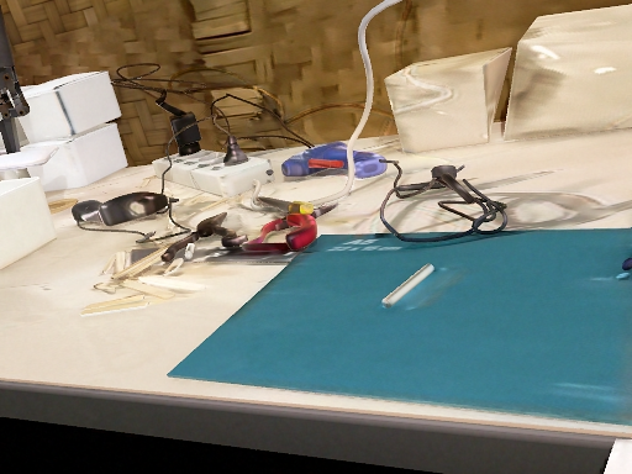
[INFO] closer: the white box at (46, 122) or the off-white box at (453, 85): the off-white box
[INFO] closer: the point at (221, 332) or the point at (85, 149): the point at (221, 332)
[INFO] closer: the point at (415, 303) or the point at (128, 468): the point at (415, 303)
